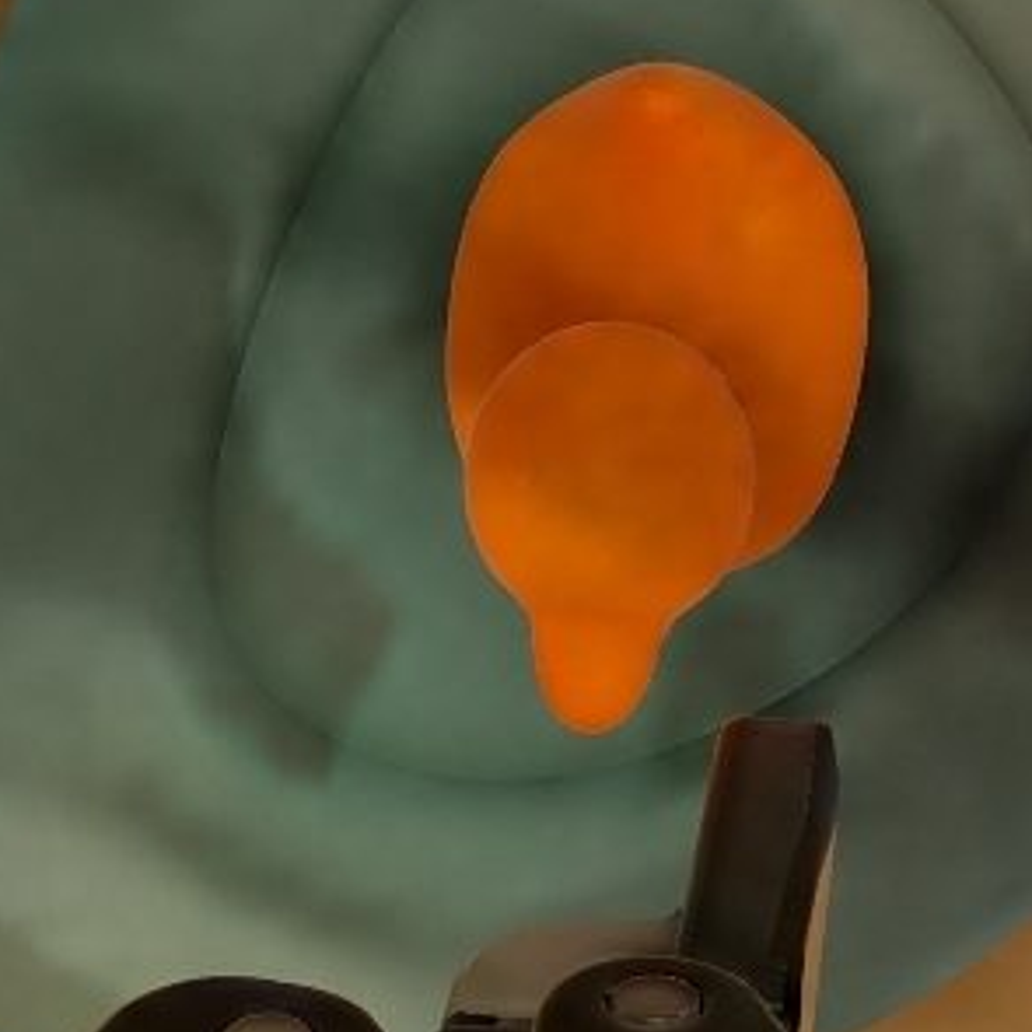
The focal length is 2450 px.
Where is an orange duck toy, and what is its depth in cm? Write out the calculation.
Location: (603, 243)
Edges: (655, 63), (655, 660)
Size in the image = 660 - 63 = 597 px
Real size ≈ 4.8 cm
Distance from the camera = focal length * real size / size in the image = 2450 * 4.8 / 597 = 19.7 cm
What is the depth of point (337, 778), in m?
0.246
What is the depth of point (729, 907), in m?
0.137
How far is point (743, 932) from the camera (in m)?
0.134
